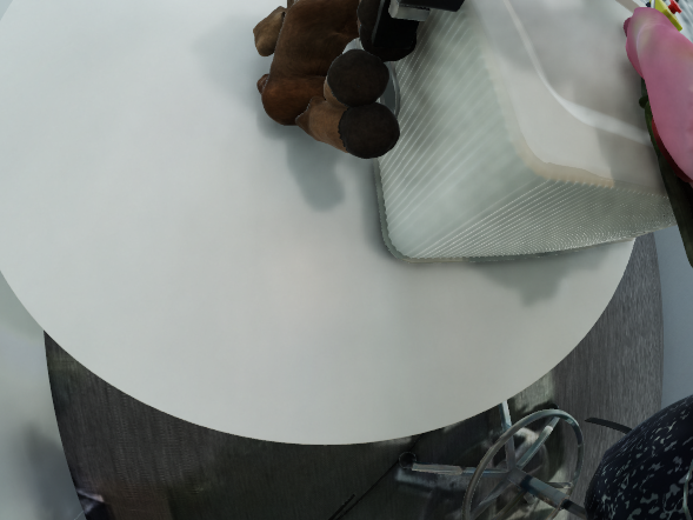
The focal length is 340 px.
> the spot at pixel (x=151, y=202) or the brown plush toy @ (x=321, y=104) nearer to camera
The brown plush toy @ (x=321, y=104)
> Along the viewing direction, how far away is the spot at pixel (x=422, y=122), in m?
0.189 m
> Give me the depth of the spot at pixel (x=262, y=461). [m]
0.927 m
> Along the viewing direction, how far away is the spot at pixel (x=210, y=341), in m?
0.233 m
> Work out how far the spot at pixel (x=248, y=307) is from the camera's viewpoint. [m]
0.242 m
> Checking: how far is the spot at pixel (x=207, y=467) from my camera right now, in m?
0.886 m
> How much distance separates the camera from the spot at pixel (x=317, y=448), in m?
0.969 m
